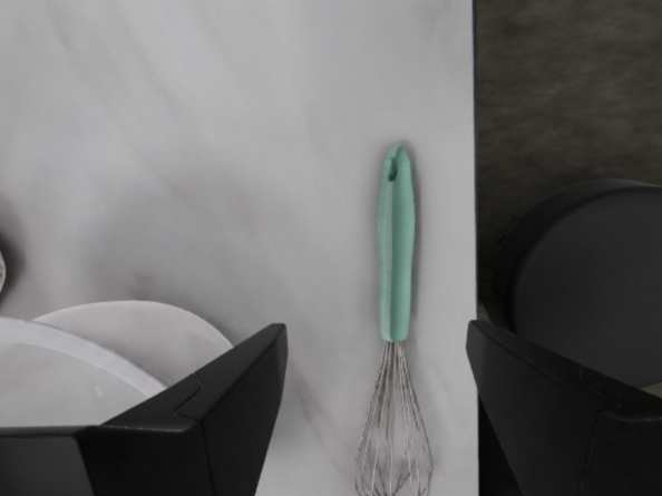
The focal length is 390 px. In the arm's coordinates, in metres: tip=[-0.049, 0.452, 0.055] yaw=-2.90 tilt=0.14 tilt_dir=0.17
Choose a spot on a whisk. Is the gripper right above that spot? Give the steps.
Whisk: pixel (398, 254)
Spot straight below the gripper: (391, 226)
Error right in the picture ≈ 0.004 m
Error up in the picture ≈ -0.020 m
Picture right, in the arm's axes = (cos(yaw), sin(yaw)) = (cos(-2.90), sin(-2.90)) = (-0.971, -0.239)
Picture up, in the arm's axes = (-sin(yaw), cos(yaw)) = (0.239, -0.971)
Move = error right × picture right + error up × picture up = 0.004 × (-0.971, -0.239) + (-0.020) × (0.239, -0.971) = (-0.009, 0.018) m
Goal = tip + move = (-0.049, 0.452) + (-0.009, 0.018) = (-0.058, 0.470) m
Distance to move = √((-0.009)² + 0.018²) = 0.02012 m
Lined up (within 0.02 m)? 0.02012 ≥ 0.02, so no
